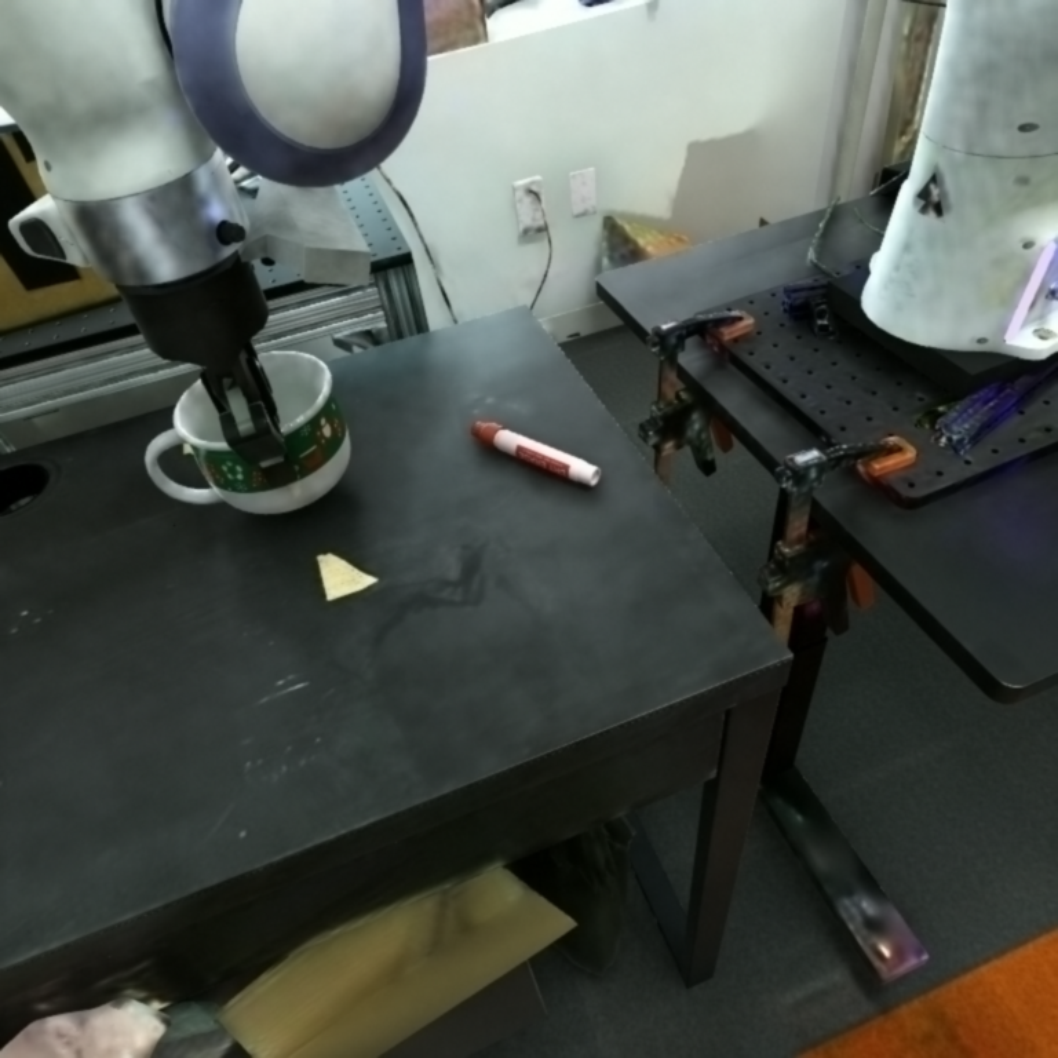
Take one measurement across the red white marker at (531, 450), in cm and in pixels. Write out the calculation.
Physical span ≈ 9.8 cm
Endpoints: (494, 435), (599, 478)
Span in pixels = √((599 - 494)² + (478 - 435)²) = 113 px
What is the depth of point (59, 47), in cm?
32.2
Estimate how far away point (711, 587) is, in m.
0.525
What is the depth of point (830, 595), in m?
0.654
